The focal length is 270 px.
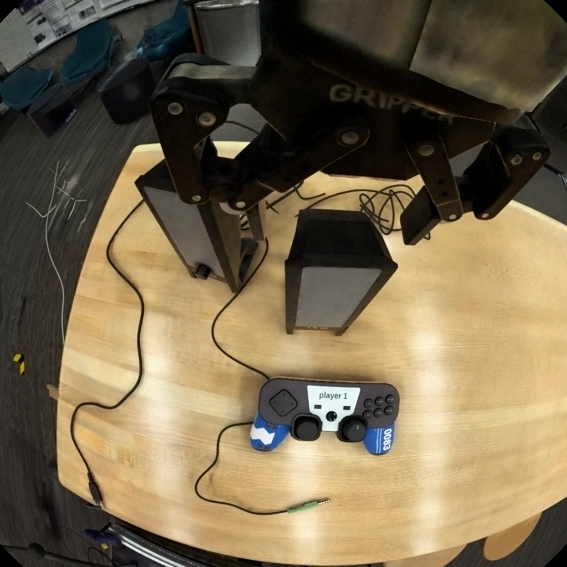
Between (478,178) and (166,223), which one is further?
(166,223)

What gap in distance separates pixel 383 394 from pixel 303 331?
11.1 centimetres

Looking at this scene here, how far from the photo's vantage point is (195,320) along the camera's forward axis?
296 millimetres

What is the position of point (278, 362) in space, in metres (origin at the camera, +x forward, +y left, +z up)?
(0.282, 0.006, -0.087)

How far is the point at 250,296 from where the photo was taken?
303mm

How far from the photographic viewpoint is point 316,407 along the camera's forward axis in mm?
228

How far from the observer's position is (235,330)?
0.292 m

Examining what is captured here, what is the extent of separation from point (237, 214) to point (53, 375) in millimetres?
1860

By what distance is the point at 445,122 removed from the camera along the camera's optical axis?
0.195ft

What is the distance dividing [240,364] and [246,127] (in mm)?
314

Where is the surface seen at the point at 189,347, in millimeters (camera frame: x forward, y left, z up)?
(287, 108, -74)

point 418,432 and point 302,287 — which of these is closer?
point 302,287

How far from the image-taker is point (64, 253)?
4.577 feet

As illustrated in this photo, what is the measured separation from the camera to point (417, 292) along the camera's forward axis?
30.2cm

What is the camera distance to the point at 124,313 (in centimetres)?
29.8

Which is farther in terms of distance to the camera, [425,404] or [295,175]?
[425,404]

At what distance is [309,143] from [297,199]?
10.96 inches
